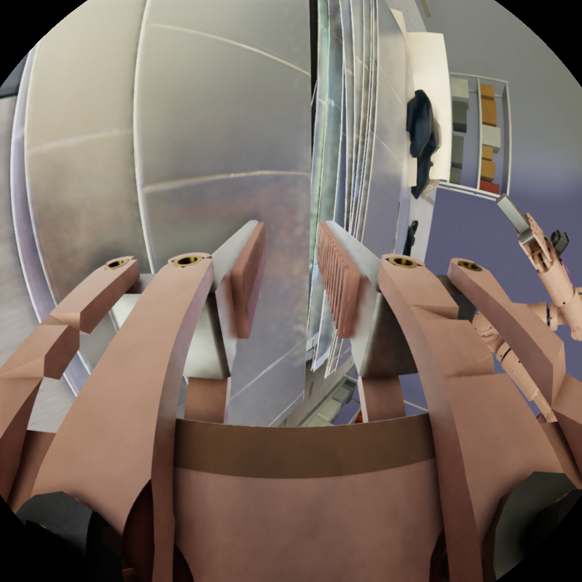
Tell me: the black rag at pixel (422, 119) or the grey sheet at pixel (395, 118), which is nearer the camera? The grey sheet is the nearer one.
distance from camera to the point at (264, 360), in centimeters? It's 14.6 centimeters away.
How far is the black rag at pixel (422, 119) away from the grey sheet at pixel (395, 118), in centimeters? Around 13.9 centimeters, point to point.
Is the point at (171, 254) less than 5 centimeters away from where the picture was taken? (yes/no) No
